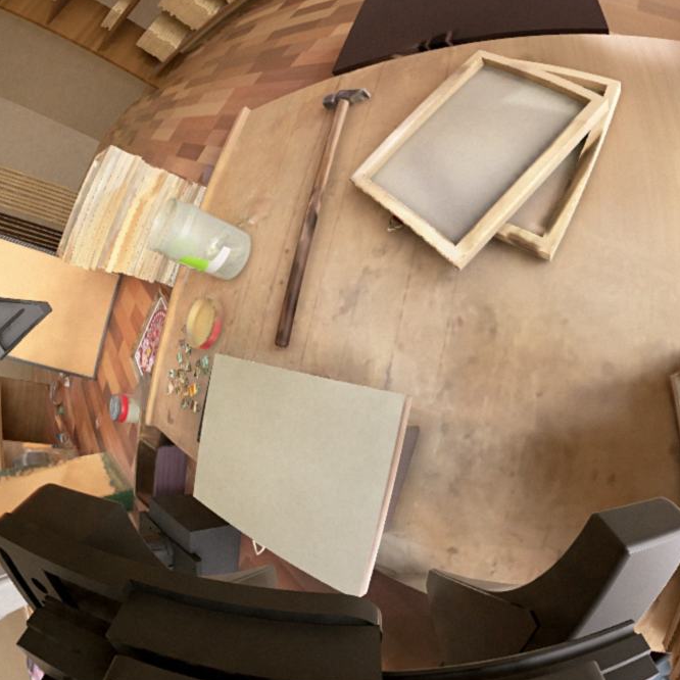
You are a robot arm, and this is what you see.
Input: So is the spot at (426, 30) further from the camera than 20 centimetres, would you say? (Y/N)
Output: Y
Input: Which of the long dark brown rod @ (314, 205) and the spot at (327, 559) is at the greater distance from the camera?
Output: The long dark brown rod @ (314, 205) is more distant.
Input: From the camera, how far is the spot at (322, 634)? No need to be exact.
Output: Somewhere near 3 centimetres.
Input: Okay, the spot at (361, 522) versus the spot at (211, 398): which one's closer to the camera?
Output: Closer: the spot at (361, 522)
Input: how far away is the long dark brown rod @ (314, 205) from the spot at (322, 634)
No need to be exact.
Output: Looks like 41 centimetres.
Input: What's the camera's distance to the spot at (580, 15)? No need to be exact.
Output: The camera is 26 centimetres from the spot at (580, 15).
